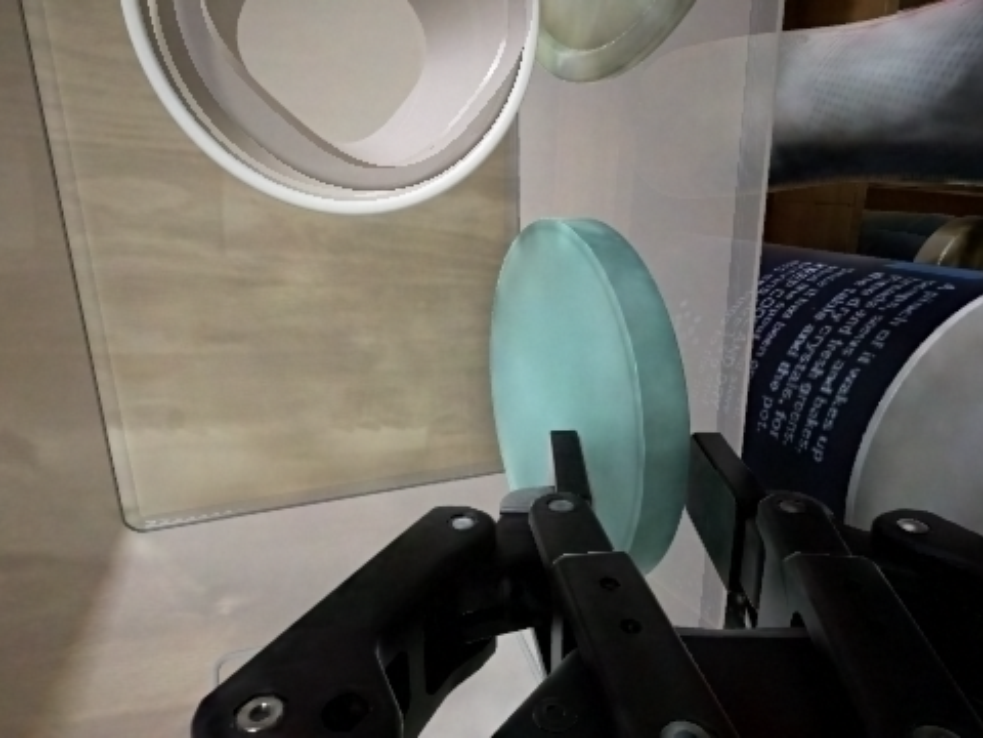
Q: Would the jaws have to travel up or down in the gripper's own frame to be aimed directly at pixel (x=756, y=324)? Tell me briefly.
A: Move the gripper up.
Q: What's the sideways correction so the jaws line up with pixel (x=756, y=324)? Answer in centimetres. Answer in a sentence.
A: I need to move sideways to line up with pixel (x=756, y=324), and the move is 3.4 centimetres right.
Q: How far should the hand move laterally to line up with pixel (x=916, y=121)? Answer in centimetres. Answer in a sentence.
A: The TCP must translate sideways to align with pixel (x=916, y=121), by 5.9 centimetres right.
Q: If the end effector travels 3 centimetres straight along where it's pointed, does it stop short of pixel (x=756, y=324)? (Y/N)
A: N
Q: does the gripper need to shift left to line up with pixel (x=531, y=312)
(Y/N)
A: Y
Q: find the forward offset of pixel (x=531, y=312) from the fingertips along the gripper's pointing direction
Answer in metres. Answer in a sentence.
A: The forward offset of pixel (x=531, y=312) from the gripper's fingertips along the gripper's pointing direction is 0.055 metres.
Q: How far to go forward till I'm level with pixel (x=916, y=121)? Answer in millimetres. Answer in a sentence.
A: The forward distance from the fingertips along the gripper's axis to pixel (x=916, y=121) is 5 millimetres.
